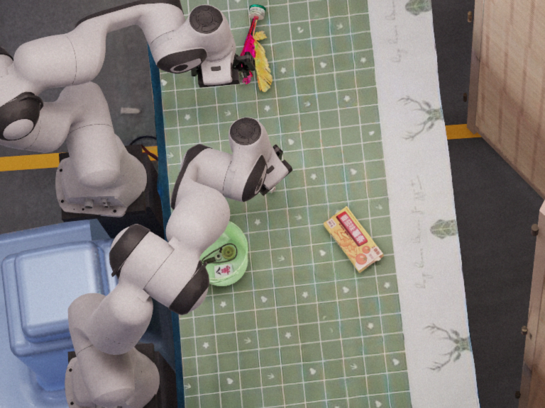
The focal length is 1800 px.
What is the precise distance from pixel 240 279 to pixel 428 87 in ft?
2.16

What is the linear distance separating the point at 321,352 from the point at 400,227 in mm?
356

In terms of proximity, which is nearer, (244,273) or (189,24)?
(189,24)

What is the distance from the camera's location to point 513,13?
13.226 feet

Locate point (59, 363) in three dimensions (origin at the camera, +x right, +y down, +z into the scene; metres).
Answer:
(-0.530, 0.396, 4.461)

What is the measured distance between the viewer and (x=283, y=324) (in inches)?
166.59

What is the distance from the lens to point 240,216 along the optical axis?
170.23 inches

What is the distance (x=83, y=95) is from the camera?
13.181 feet

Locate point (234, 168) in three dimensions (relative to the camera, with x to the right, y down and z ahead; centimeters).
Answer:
(-8.3, -7.7, 392.8)

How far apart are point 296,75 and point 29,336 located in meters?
0.91

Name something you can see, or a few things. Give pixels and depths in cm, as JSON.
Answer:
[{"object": "correction tape dispenser", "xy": [228, 253], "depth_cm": 428.0}]

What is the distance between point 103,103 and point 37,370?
81.7cm

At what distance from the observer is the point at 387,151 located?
4.33 meters

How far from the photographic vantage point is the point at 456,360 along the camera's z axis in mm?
4160

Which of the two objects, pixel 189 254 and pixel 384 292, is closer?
pixel 189 254

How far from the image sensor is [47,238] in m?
4.83

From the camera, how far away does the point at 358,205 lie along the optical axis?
14.102ft

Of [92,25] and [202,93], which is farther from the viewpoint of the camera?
[202,93]
